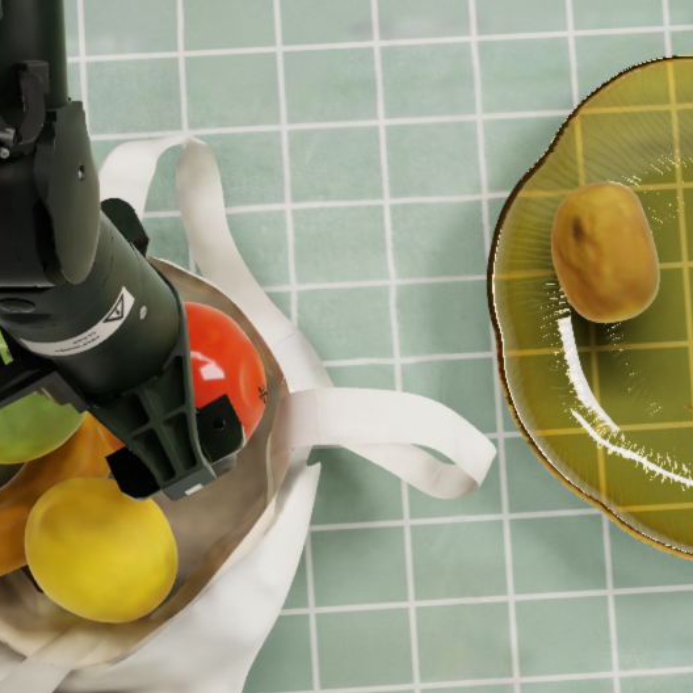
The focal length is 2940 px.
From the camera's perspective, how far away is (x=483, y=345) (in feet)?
4.605

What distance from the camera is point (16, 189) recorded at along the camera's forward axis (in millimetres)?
1021

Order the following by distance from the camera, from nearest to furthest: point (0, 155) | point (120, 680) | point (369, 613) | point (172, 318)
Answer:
point (0, 155), point (172, 318), point (120, 680), point (369, 613)

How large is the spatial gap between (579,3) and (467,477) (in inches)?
9.85

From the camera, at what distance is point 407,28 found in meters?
1.425

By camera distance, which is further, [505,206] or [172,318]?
[505,206]

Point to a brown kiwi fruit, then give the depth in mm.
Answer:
[603,281], 1360 mm

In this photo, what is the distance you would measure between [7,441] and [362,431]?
16.4 centimetres

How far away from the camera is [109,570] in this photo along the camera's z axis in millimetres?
1290

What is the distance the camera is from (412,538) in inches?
54.66

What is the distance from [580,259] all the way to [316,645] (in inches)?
8.62

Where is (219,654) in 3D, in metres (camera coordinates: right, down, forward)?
(-0.056, 0.135, 1.288)

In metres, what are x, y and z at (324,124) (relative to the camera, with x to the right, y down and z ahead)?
(-0.010, -0.107, 1.416)

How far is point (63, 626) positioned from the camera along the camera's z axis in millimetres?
1337

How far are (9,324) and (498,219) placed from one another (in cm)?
34.1

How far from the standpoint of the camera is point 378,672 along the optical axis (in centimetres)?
137.8

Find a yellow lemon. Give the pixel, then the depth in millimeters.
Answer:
[80,533], 1287 millimeters

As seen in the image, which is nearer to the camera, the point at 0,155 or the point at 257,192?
the point at 0,155

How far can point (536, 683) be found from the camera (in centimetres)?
138.1
